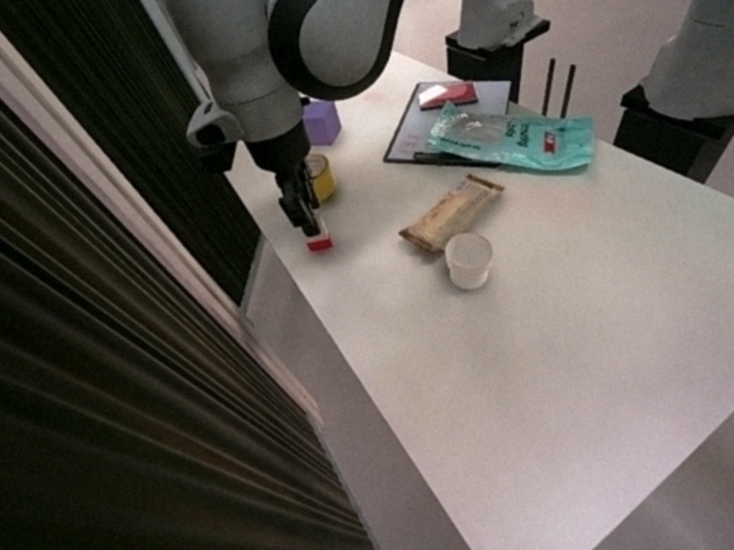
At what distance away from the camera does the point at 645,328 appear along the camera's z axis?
1.406 ft

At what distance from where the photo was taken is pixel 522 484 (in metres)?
0.373

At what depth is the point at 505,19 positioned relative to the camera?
32.26 inches

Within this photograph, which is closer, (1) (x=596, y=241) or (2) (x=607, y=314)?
(2) (x=607, y=314)

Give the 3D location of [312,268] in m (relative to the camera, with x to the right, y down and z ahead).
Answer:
(-0.083, -0.014, 0.587)

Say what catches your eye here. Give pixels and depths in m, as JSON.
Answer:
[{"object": "snack package", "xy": [437, 233], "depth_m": 0.534}, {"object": "clipboard", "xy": [450, 157], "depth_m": 0.658}, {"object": "teal cleaning cloth package", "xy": [477, 129], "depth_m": 0.659}]

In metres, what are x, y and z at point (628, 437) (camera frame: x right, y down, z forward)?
(0.255, 0.157, 0.375)

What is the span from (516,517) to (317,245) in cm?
41.6

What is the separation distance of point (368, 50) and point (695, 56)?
0.587 meters

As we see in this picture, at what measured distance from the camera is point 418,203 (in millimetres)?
623

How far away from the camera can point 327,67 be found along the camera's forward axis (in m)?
0.281

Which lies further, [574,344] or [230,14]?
[574,344]

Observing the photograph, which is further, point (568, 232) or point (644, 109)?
point (644, 109)

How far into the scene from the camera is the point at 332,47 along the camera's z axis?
27.0cm

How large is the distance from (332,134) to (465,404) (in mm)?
586

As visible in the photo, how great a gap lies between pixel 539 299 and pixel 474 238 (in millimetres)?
112

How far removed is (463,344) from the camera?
18.30 inches

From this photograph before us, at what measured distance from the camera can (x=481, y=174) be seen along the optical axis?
63.4cm
